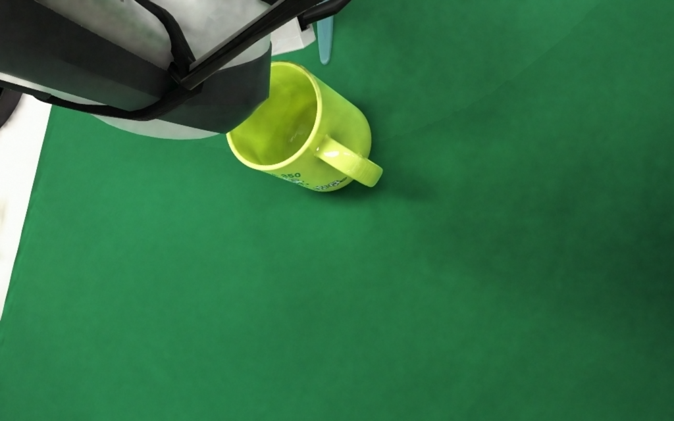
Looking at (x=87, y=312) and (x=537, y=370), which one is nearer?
(x=537, y=370)

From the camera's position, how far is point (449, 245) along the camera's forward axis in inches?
19.24

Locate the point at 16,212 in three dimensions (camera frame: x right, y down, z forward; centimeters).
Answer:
(-39.7, 0.3, 77.2)

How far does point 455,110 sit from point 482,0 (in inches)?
3.65

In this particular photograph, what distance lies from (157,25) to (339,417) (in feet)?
1.24

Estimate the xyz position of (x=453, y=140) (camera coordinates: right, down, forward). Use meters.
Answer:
(0.094, -0.057, 0.503)

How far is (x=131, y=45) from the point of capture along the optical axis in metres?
0.19

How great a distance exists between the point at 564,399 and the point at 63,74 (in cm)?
39.2

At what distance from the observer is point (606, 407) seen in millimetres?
423

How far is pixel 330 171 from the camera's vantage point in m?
0.50

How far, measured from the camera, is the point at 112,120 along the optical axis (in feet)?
0.86

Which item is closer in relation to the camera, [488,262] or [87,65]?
[87,65]

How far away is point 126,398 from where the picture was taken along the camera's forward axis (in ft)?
2.01

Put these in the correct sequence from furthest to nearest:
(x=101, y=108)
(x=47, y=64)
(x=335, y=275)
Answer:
(x=335, y=275) → (x=101, y=108) → (x=47, y=64)

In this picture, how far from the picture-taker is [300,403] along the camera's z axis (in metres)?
0.53

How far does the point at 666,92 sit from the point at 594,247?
0.12 metres

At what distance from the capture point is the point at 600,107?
45.4cm
